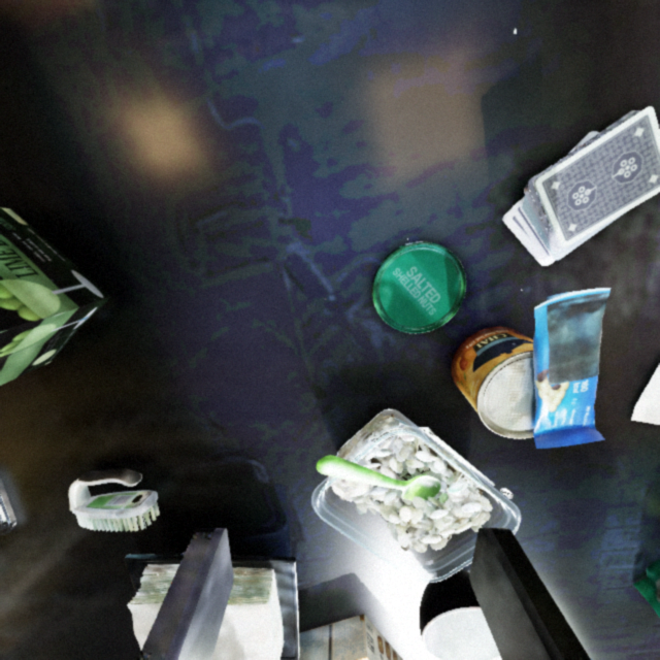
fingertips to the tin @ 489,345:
22.6 cm
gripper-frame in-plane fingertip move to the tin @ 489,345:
Right by 13.8 cm / down by 1.3 cm
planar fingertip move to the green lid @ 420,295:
Right by 8.0 cm / up by 2.8 cm
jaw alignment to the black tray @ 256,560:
Left by 9.8 cm / down by 29.9 cm
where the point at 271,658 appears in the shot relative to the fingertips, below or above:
Below
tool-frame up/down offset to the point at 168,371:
Down by 6.0 cm
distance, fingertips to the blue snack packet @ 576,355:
21.9 cm
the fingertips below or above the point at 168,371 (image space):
Below
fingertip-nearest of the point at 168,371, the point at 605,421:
The point at 168,371
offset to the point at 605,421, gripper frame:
Right by 30.1 cm / down by 11.4 cm / forward by 20.8 cm
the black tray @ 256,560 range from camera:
35.4 cm
